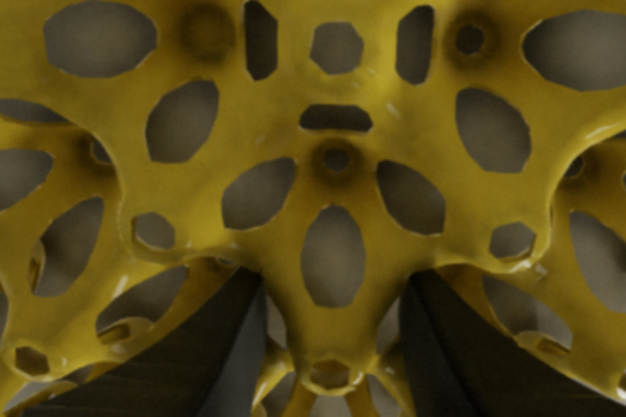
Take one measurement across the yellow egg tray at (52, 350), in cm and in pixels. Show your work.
Real size ≈ 16.1 cm
Opposite edges: (38, 185), (625, 185)
Size in pixels = 625 - 38 = 587 px
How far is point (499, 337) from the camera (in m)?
0.08
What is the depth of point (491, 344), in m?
0.08
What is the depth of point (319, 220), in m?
0.14
